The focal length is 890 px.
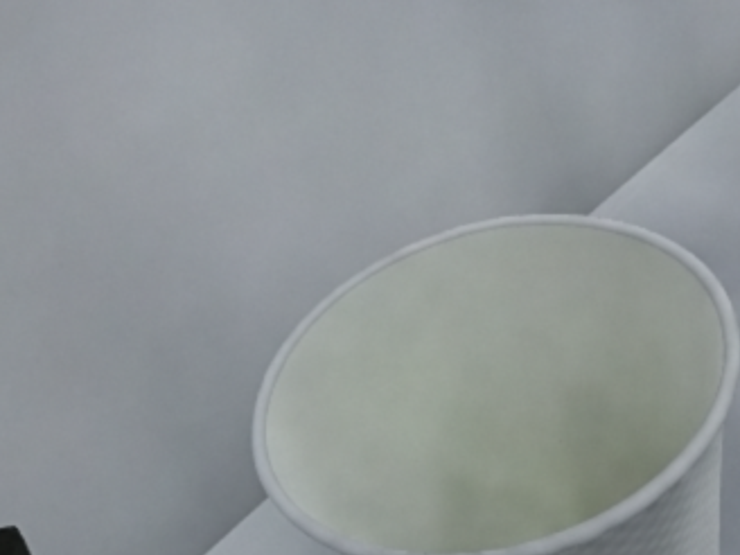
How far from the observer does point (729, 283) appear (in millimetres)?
311

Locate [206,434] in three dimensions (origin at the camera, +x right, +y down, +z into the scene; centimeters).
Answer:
(-5.9, 5.5, 31.2)

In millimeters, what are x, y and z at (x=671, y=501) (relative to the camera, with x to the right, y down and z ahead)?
(44, 33, 123)

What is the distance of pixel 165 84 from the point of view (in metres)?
0.268

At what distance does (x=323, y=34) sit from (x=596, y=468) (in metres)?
0.170

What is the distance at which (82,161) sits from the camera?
10.23 inches

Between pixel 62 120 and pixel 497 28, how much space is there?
170mm

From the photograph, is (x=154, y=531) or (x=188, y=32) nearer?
(x=188, y=32)

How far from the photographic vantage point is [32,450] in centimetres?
27.4

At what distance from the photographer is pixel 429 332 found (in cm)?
19.3

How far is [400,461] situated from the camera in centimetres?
19.5

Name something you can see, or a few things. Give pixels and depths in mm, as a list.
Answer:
- white paper cup (529, 368): 199 mm

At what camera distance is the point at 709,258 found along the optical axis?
32.5cm

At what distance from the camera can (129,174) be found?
270 millimetres

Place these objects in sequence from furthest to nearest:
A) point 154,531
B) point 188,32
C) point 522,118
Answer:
1. point 522,118
2. point 154,531
3. point 188,32

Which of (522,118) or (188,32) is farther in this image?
(522,118)

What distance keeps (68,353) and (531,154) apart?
0.201 meters

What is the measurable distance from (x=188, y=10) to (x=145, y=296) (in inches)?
3.61
